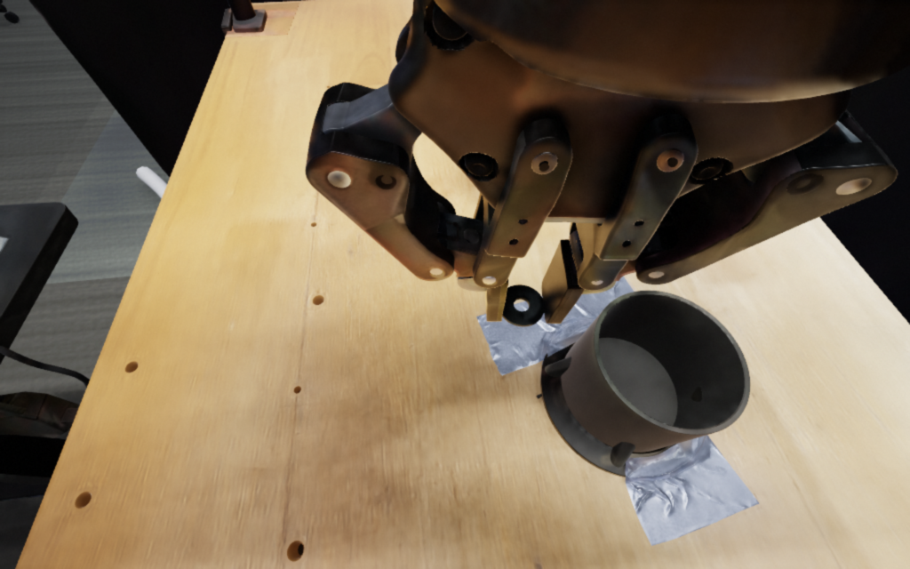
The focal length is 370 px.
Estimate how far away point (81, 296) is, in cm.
127.2
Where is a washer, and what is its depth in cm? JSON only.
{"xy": [512, 296], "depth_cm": 17.3}
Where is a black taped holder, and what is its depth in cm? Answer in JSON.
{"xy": [597, 403], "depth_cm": 20.1}
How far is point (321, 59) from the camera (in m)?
0.468
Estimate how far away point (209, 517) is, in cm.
21.2
